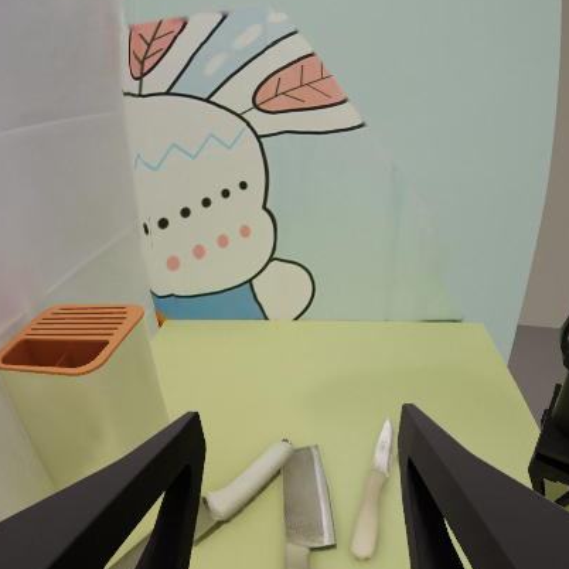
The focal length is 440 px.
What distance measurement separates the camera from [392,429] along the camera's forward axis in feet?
1.750

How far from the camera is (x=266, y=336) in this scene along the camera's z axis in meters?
0.781

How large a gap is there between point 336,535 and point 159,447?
388 mm

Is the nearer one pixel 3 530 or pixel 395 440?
pixel 3 530

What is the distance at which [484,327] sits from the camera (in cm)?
77.2

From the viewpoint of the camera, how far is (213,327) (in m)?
0.821

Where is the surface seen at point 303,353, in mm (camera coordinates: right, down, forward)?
(32, 115, 723)

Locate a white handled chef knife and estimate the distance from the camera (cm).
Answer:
(230,497), 42.4 cm

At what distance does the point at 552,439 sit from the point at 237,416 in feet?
1.350

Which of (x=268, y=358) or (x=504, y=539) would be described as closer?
(x=504, y=539)

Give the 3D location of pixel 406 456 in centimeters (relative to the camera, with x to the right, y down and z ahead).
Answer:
(2.9, 4.1, 9.7)

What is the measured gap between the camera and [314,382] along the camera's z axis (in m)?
0.645

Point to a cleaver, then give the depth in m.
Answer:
(307, 506), 0.426 m

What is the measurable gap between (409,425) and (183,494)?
0.192 ft

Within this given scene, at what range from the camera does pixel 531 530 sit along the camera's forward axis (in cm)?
4.5

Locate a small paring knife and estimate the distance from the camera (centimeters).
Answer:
(378, 476), 45.2 centimeters

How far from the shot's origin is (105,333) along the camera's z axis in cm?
41.6

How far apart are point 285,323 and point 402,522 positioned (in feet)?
1.553

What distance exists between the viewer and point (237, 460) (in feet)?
1.653

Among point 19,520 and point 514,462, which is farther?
point 514,462
